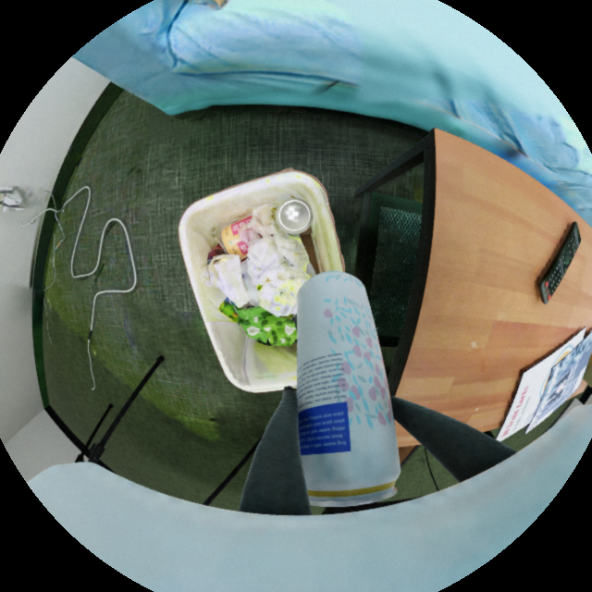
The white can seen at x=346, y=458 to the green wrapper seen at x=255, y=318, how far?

The distance is about 35.4 cm.

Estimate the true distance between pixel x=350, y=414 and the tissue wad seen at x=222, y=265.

Around 30.4 cm, point to point.

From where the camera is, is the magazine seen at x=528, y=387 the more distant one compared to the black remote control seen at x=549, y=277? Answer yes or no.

Yes

